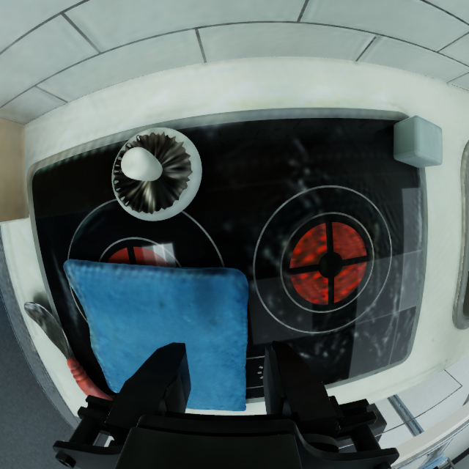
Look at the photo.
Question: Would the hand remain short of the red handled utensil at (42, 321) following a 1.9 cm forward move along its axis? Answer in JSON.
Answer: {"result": true}

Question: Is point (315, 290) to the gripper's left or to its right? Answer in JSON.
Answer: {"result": "right"}

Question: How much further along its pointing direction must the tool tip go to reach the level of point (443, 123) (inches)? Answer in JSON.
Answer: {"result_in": 1.7}

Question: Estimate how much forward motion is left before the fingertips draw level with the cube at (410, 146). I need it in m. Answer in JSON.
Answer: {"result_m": 0.019}

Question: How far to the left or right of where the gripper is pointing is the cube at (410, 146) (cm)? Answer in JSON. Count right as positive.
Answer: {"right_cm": 10.1}

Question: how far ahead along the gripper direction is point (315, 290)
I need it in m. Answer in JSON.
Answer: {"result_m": 0.036}

